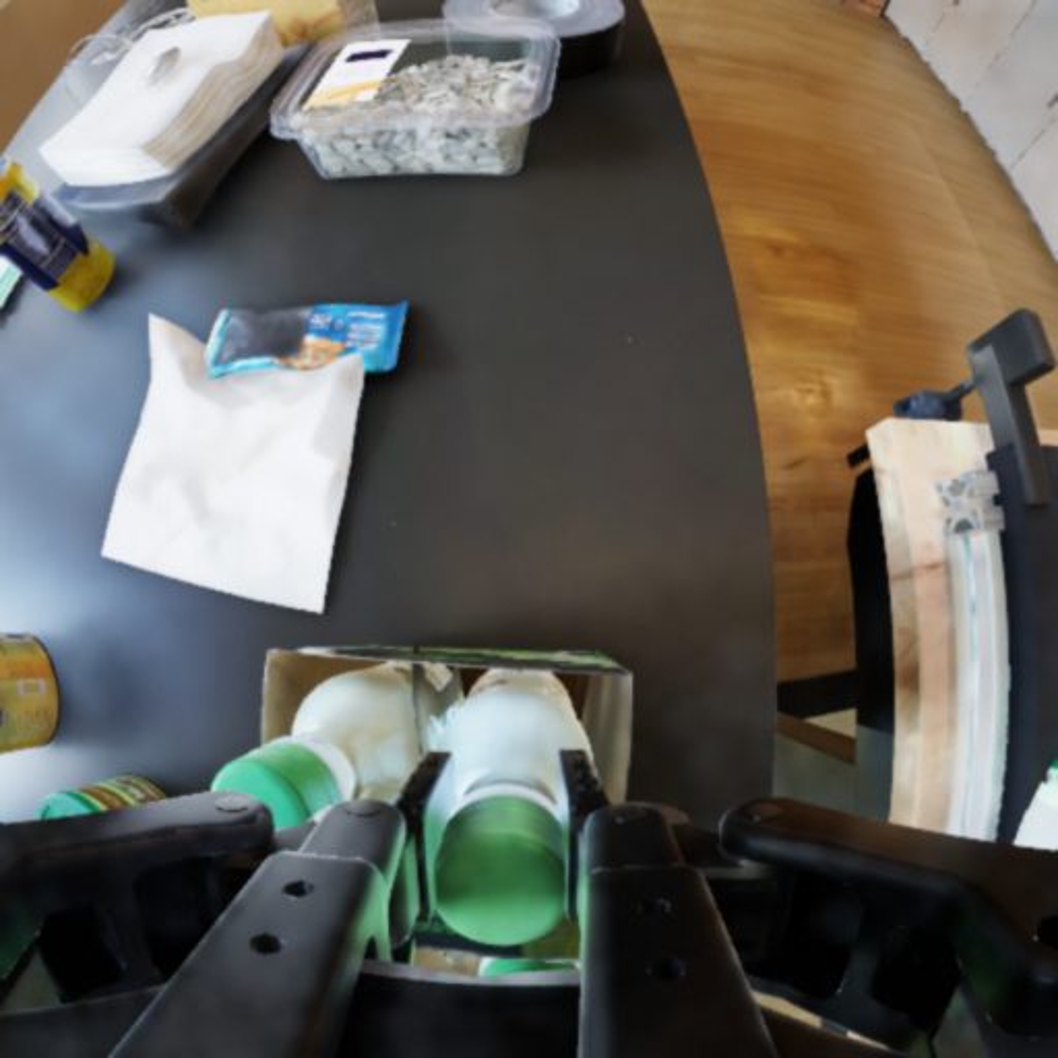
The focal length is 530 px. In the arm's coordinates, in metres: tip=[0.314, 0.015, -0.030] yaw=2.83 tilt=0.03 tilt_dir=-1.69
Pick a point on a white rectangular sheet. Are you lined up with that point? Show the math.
White rectangular sheet: at (269, 505)
Going straight down, the gripper lands at: (507, 789)
Offset right in the picture ≈ -0.137 m
Offset up in the picture ≈ 0.097 m
Picture right, in the arm's axes = (cos(yaw), sin(yaw)) = (cos(2.83), sin(2.83)) = (-0.952, 0.307)
Picture up, in the arm's axes = (-sin(yaw), cos(yaw)) = (-0.307, -0.952)
Move = offset right · picture right + offset up · picture up = -0.137 · (-0.952, 0.307) + 0.097 · (-0.307, -0.952) = (0.101, -0.134) m
Goal = tip + move = (0.314, 0.015) + (0.101, -0.134) = (0.415, -0.119) m
Length of the move = √(0.101² + (-0.134)²) = 0.168 m
Lined up (within 0.02 m)? 0.168 ≥ 0.02, so no
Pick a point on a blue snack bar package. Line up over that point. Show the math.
Blue snack bar package: at (246, 344)
Going straight down, the gripper lands at: (507, 789)
Offset right in the picture ≈ -0.164 m
Offset up in the picture ≈ 0.194 m
Picture right, in the arm's axes = (cos(yaw), sin(yaw)) = (cos(2.83), sin(2.83)) = (-0.952, 0.307)
Picture up, in the arm's axes = (-sin(yaw), cos(yaw)) = (-0.307, -0.952)
Move = offset right · picture right + offset up · picture up = -0.164 · (-0.952, 0.307) + 0.194 · (-0.307, -0.952) = (0.097, -0.235) m
Goal = tip + move = (0.314, 0.015) + (0.097, -0.235) = (0.411, -0.220) m
Length of the move = √(0.097² + (-0.235)²) = 0.254 m
Lined up before moving (within 0.02 m)? 0.254 ≥ 0.02, so no
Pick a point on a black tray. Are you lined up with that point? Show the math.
Black tray: at (178, 199)
Going straight down, the gripper lands at: (507, 789)
Offset right in the picture ≈ -0.254 m
Offset up in the picture ≈ 0.325 m
Picture right, in the arm's axes = (cos(yaw), sin(yaw)) = (cos(2.83), sin(2.83)) = (-0.952, 0.307)
Picture up, in the arm's axes = (-sin(yaw), cos(yaw)) = (-0.307, -0.952)
Move = offset right · picture right + offset up · picture up = -0.254 · (-0.952, 0.307) + 0.325 · (-0.307, -0.952) = (0.142, -0.387) m
Goal = tip + move = (0.314, 0.015) + (0.142, -0.387) = (0.456, -0.372) m
Length of the move = √(0.142² + (-0.387)²) = 0.412 m
Lined up (within 0.02 m)? 0.412 ≥ 0.02, so no
